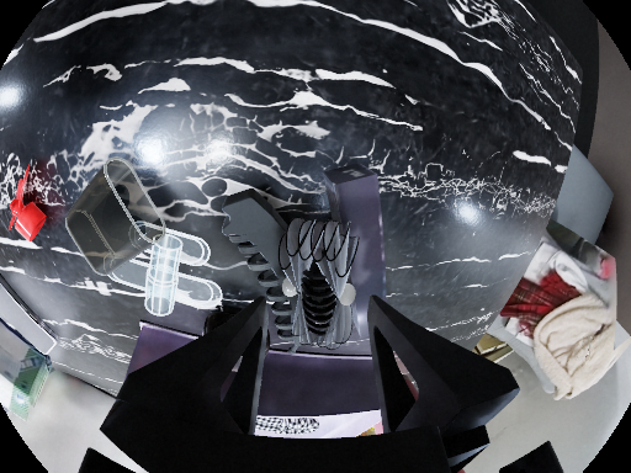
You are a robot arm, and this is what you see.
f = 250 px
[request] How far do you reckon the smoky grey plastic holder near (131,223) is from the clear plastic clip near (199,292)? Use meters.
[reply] 0.066 meters or so.
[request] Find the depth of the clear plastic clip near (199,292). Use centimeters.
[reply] That's 13.7 centimeters.
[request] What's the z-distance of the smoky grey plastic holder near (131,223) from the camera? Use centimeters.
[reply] I'd estimate 8.6 centimeters.
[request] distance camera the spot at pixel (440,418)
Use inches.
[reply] I'd estimate 1.6 inches.
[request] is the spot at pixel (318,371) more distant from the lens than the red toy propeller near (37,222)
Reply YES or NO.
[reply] YES
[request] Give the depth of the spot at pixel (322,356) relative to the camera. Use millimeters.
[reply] It's about 197 millimeters away.
